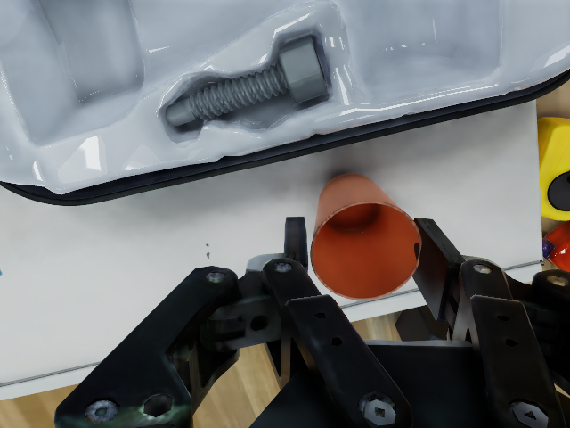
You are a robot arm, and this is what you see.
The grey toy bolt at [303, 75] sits 129 millimeters from the camera.
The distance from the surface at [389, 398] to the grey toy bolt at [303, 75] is 92 millimeters.
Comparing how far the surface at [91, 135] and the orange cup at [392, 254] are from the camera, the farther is the orange cup at [392, 254].
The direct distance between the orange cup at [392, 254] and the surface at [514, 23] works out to 94 millimeters.
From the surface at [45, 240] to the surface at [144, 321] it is 146 millimeters.
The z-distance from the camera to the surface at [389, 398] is 76 millimeters.
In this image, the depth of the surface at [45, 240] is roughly 217 millimeters.
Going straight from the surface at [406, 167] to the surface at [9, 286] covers 210 millimeters.
